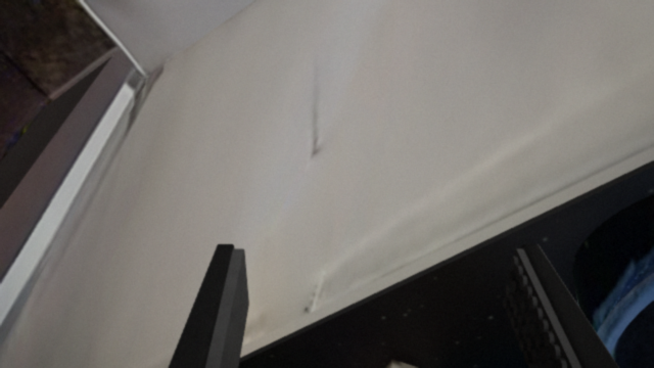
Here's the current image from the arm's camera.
the spot at pixel 562,352 camera distance - 12.7 cm
camera range to the spot at pixel 241,328 - 15.4 cm
the spot at pixel 629,333 vs the spot at pixel 524,340 nearer - the spot at pixel 524,340
depth to the spot at pixel 194,353 - 12.5 cm
camera range to the spot at pixel 208,315 - 13.5 cm
3D dist the spot at pixel 241,328 to the spot at pixel 524,340 - 7.3 cm
